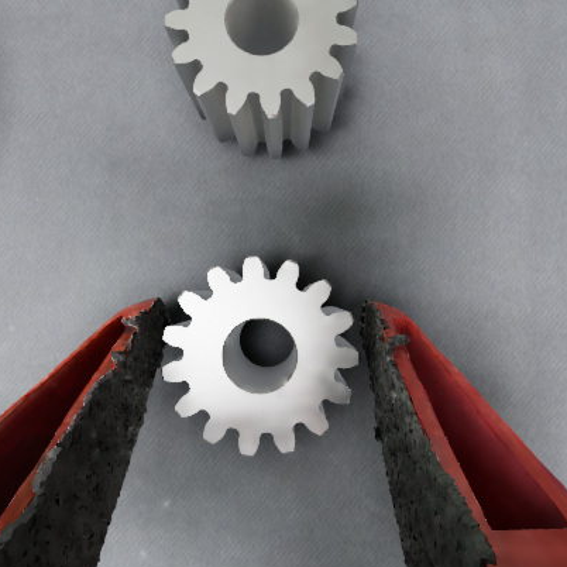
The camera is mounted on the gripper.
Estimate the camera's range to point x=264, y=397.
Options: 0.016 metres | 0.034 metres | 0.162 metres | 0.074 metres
0.074 metres

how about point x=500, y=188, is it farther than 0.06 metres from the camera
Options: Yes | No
Yes

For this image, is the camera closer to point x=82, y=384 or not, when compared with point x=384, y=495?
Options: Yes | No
Yes

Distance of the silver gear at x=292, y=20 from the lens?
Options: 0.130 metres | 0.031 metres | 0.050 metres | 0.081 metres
0.081 metres

